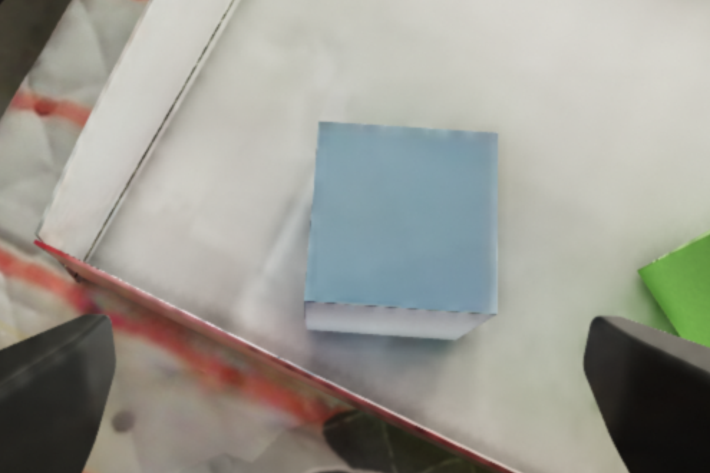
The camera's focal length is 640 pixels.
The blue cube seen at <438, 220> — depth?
Roughly 20.3 cm from the viewpoint.
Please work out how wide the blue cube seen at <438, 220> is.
I'd put it at 5.9 cm.
